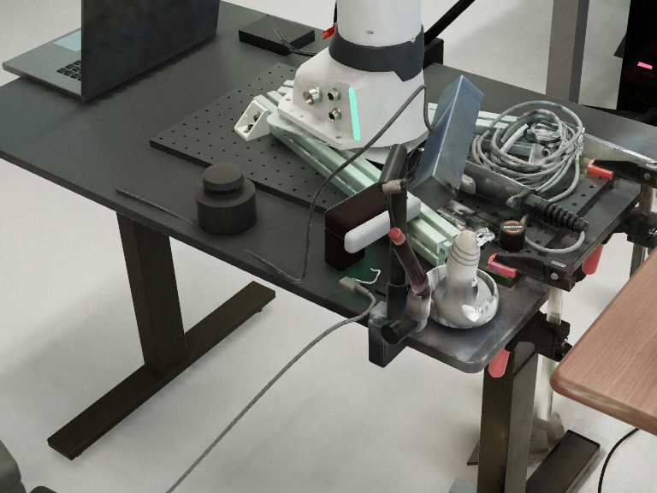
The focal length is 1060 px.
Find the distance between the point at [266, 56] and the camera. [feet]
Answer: 6.0 ft
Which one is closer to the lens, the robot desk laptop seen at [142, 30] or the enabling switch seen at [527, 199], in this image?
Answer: the enabling switch
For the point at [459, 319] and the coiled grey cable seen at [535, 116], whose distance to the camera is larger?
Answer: the coiled grey cable seen at [535, 116]
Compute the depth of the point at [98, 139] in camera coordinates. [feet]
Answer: 5.3 ft
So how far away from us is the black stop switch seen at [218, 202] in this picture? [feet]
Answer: 4.5 ft
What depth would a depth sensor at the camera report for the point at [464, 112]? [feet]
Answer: 3.4 ft
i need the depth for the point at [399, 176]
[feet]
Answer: 3.6 ft
